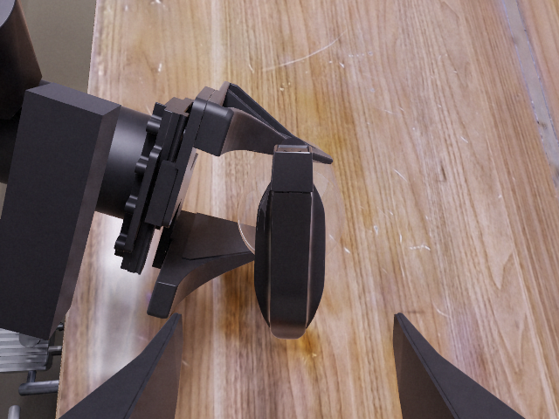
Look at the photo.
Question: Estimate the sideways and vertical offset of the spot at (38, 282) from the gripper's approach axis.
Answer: left: 9.0 centimeters; up: 1.3 centimeters

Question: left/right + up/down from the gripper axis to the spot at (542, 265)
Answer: right: 24.5 centimeters; down: 9.2 centimeters

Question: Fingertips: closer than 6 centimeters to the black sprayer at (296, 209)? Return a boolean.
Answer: true

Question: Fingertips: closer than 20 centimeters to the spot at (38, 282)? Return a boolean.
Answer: true

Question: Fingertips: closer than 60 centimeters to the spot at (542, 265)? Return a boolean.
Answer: true

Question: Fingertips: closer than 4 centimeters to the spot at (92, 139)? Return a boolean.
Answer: false

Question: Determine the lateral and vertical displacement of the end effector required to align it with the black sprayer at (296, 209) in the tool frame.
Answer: right: 0.3 centimeters; up: 3.7 centimeters

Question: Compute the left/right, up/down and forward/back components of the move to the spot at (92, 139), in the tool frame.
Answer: left: 6.5 centimeters; up: 6.5 centimeters; forward: 0.8 centimeters

